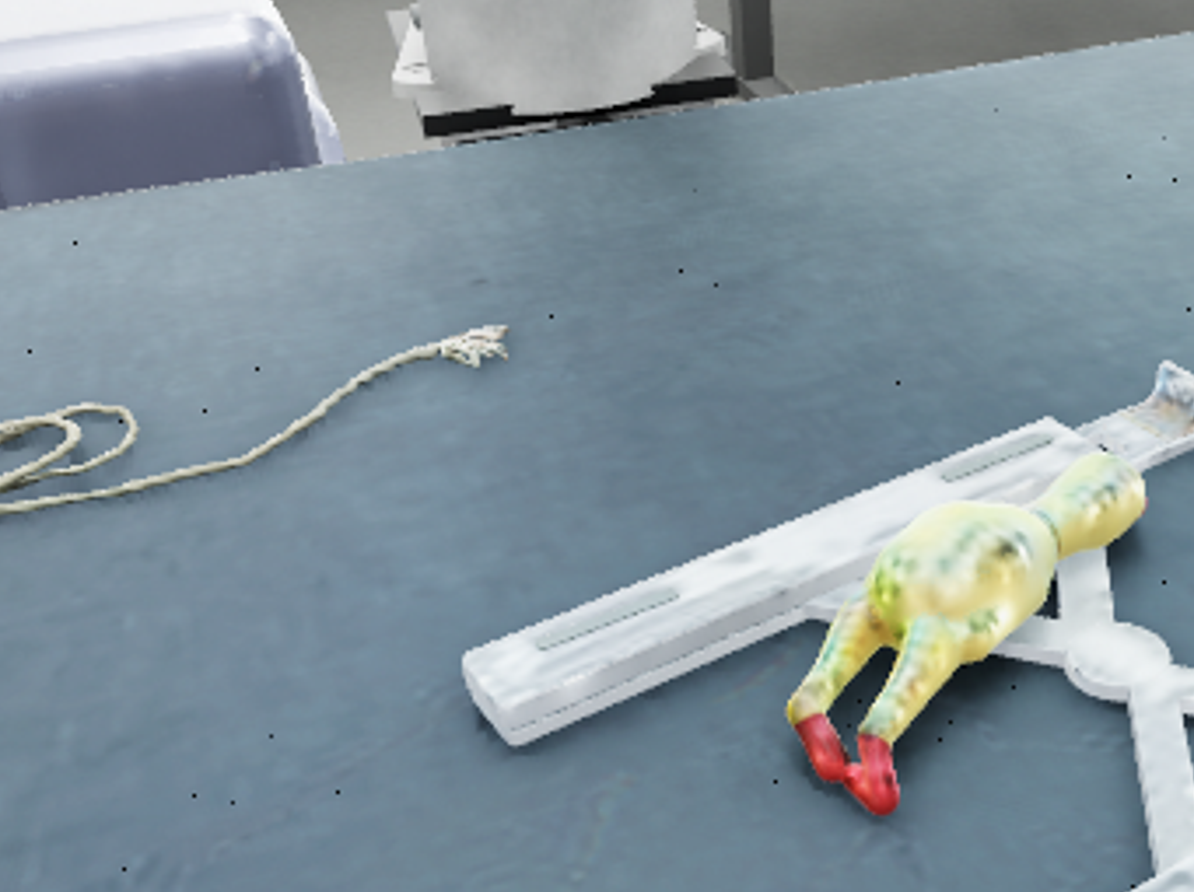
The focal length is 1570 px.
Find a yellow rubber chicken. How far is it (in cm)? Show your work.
Pixel: (954, 599)
Opposite edges: (886, 545), (1000, 641)
Apparent size = √((1000 - 886)² + (641 - 545)²) = 149 px
Physical size ≈ 4.0 cm
Depth = focal length × physical size / apparent size = 1570 × 4.0 / 149 = 42.1 cm
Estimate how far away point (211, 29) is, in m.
0.908
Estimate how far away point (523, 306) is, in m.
0.653
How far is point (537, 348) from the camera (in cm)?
62.1
